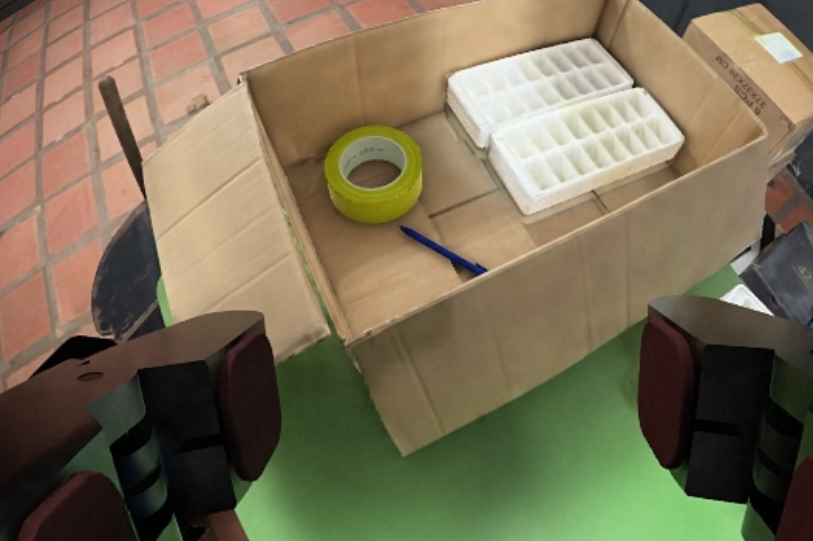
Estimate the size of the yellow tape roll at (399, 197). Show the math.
Physical size: about 10.9 cm
Opposite edges: (324, 174), (421, 174)
Size in the image = 421 - 324 = 97 px
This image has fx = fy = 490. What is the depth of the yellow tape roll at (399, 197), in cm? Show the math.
Depth = focal length * physical size / size in the image = 490 * 10.9 / 97 = 55.1 cm
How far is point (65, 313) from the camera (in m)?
1.146
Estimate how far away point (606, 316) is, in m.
0.439
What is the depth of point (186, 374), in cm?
7.9
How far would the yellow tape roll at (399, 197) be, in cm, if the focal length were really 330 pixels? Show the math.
Depth = focal length * physical size / size in the image = 330 * 10.9 / 97 = 37.1 cm
